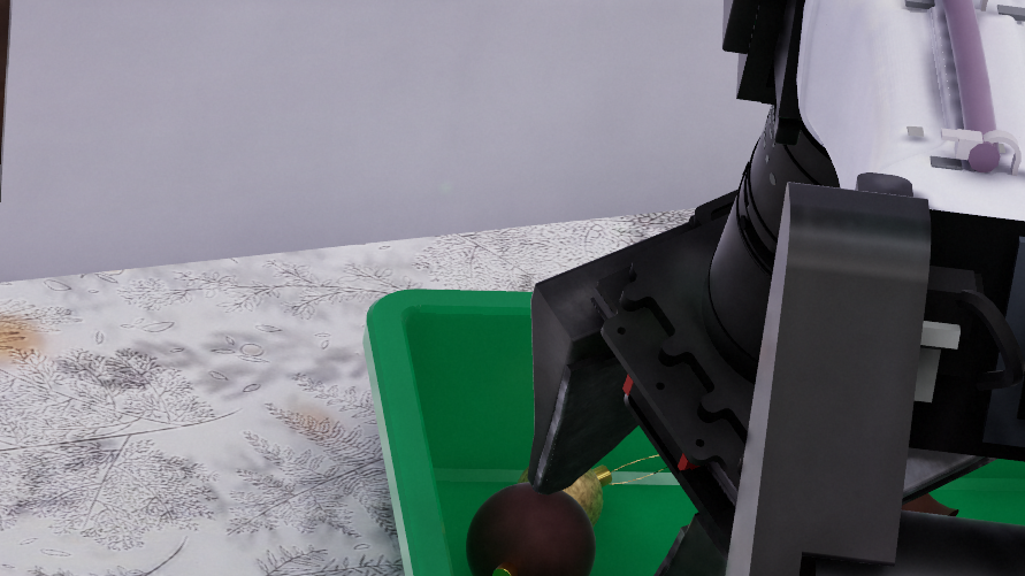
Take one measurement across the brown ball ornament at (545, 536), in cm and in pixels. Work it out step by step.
True size ~ 3.9 cm
Edges: (470, 572), (587, 517)
Size in the image = sqrt((587 - 470)**2 + (572 - 517)**2) = 129 px
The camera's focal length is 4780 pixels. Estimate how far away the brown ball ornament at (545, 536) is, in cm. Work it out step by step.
Distance = focal length * true size / size in the image = 4780 * 3.9 / 129 = 144.5 cm
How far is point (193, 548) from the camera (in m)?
1.48
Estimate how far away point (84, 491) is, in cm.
149.6
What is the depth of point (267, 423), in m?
1.54
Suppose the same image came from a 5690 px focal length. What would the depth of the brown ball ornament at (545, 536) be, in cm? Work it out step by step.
Distance = focal length * true size / size in the image = 5690 * 3.9 / 129 = 172.0 cm
